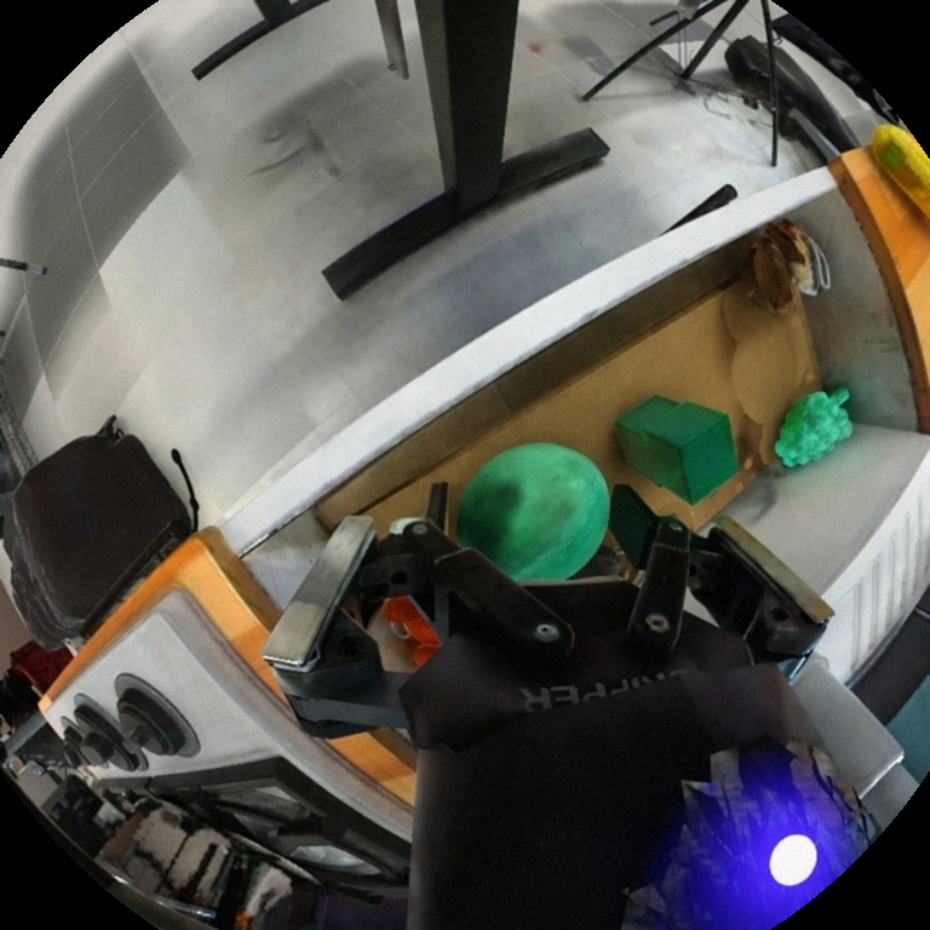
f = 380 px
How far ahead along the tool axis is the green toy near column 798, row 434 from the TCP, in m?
~0.019 metres
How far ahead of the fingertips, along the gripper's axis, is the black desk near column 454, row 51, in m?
~0.181 metres
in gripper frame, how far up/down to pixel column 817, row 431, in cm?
Up: 3.3 centimetres
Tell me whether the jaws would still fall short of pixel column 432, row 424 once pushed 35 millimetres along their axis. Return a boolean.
False
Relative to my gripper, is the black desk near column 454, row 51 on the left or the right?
Left
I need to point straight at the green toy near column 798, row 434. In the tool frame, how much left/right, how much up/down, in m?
Right: 0.182 metres / up: 0.027 metres
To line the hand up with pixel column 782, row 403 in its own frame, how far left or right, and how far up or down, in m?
Right: 0.188 metres / up: 0.041 metres
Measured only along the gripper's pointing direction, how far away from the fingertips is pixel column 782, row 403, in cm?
~4.5 centimetres
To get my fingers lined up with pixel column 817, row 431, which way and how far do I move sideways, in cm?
Right: 18.9 centimetres
